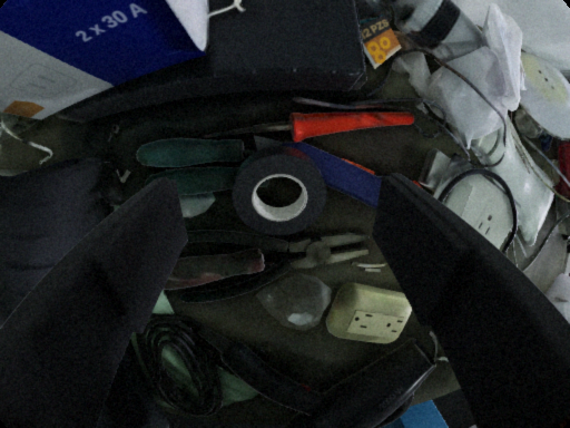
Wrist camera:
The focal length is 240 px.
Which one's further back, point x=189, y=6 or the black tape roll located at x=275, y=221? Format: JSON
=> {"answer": "black tape roll located at x=275, y=221"}
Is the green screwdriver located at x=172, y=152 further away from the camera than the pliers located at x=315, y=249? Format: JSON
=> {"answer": false}
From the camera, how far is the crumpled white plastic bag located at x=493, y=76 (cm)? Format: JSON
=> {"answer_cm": 15}
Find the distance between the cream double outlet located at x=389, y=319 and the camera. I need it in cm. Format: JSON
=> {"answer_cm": 23}
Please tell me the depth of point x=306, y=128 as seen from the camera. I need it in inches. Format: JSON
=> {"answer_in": 8}
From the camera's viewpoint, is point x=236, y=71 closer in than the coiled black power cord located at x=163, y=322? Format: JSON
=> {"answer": true}
